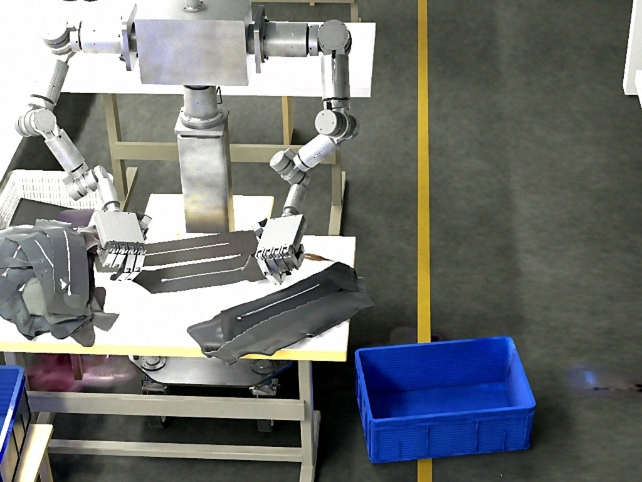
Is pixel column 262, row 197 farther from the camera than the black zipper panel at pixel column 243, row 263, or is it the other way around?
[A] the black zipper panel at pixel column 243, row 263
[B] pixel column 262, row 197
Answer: B
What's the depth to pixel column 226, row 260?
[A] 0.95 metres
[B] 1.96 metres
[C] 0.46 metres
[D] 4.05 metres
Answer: D
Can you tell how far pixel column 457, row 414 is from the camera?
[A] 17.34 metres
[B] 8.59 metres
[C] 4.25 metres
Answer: C
